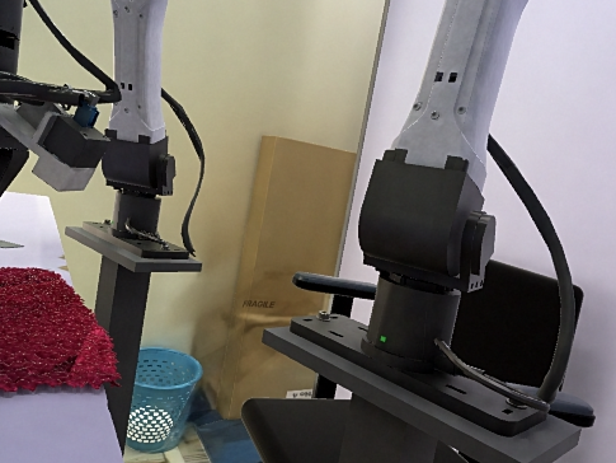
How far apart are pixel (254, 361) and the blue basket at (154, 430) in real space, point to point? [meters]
about 0.470 m
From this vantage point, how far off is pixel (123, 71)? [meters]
about 0.626 m
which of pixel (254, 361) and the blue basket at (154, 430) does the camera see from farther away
pixel (254, 361)
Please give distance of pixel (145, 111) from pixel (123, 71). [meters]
about 0.052 m
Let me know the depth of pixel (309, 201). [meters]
about 2.084 m
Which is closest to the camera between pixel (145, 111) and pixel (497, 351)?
pixel (145, 111)
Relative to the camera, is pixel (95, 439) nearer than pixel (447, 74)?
yes
